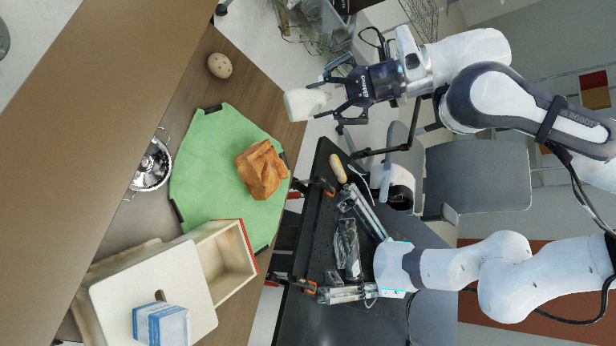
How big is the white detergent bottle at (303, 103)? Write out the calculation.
Real size: about 8.9 cm
Endpoints: (285, 106), (328, 100)
Size in the image = sqrt((328 - 285)^2 + (106 - 100)^2) = 43 px
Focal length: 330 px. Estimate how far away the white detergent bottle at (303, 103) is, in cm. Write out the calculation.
Distance = focal length * real size / size in the image = 330 * 8.9 / 43 = 68.3 cm
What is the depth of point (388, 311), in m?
1.13
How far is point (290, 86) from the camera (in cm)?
199.4
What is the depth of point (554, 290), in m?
0.72
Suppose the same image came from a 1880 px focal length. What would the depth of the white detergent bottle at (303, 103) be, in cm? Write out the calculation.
Distance = focal length * real size / size in the image = 1880 * 8.9 / 43 = 389.1 cm
